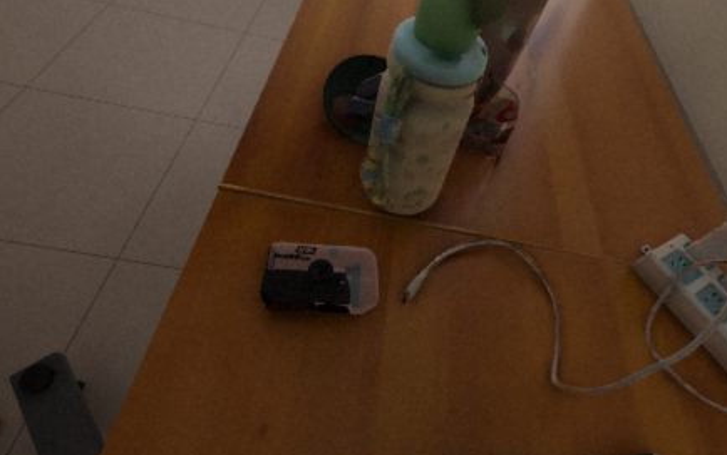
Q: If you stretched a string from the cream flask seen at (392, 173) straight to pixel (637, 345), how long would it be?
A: 28.2 cm.
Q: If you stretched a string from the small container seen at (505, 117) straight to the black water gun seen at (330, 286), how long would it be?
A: 27.6 cm.
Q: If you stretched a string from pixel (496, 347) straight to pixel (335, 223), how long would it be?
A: 18.9 cm.
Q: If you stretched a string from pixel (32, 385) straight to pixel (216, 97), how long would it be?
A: 111.7 cm.
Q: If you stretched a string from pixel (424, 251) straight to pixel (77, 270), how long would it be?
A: 112.7 cm.
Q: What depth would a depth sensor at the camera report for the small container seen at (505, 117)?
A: 41.4 cm.
